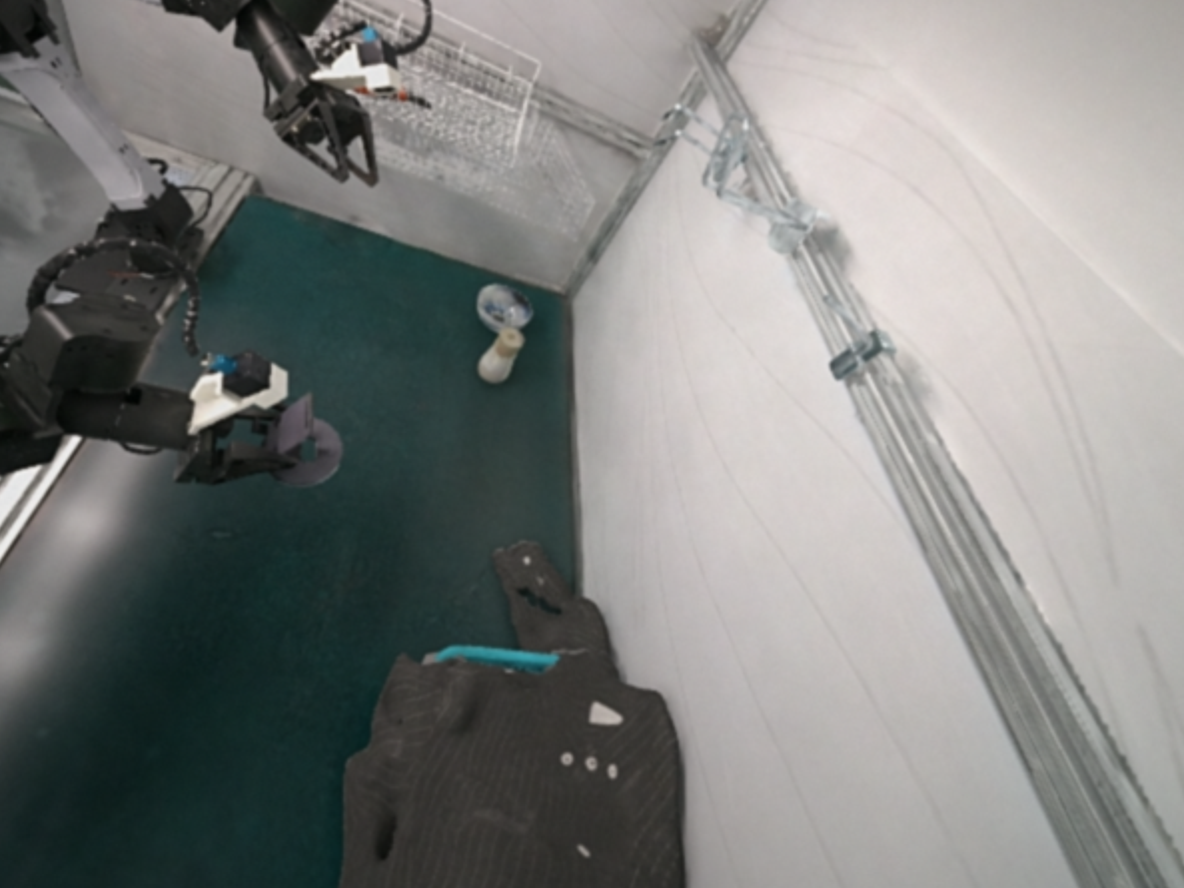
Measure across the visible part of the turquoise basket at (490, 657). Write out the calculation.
True span ≈ 14.3 cm
Edge pixels: (441, 651), (553, 664)
Span in pixels = √((553 - 441)² + (664 - 651)²) = 113 px
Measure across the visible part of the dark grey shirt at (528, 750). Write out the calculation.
True span ≈ 33.5 cm
Edge pixels: (363, 750), (678, 750)
Span in pixels = 678 - 363 = 315 px
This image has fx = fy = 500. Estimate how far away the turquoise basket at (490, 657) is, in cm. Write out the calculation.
Distance from the camera = focal length × true span / span in pixels = 500 × 14.3 / 113 = 63.3 cm
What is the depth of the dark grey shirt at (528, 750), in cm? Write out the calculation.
Distance from the camera = focal length × true span / span in pixels = 500 × 33.5 / 315 = 53.2 cm
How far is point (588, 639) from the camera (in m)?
0.70
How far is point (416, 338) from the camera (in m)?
0.97
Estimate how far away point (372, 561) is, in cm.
71.1
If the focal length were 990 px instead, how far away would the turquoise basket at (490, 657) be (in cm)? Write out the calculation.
Distance from the camera = focal length × true span / span in pixels = 990 × 14.3 / 113 = 125.3 cm
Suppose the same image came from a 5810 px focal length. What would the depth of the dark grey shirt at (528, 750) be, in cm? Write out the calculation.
Distance from the camera = focal length × true span / span in pixels = 5810 × 33.5 / 315 = 617.9 cm
